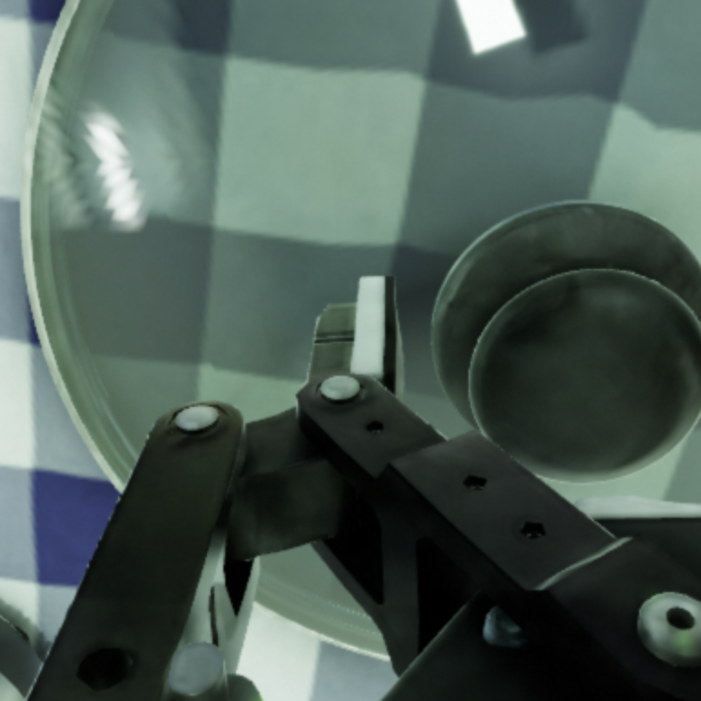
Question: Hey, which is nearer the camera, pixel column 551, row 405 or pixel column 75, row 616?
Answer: pixel column 75, row 616

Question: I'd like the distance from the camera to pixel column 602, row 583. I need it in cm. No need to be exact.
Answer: 8 centimeters

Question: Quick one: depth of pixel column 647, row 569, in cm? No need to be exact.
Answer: 8 centimeters

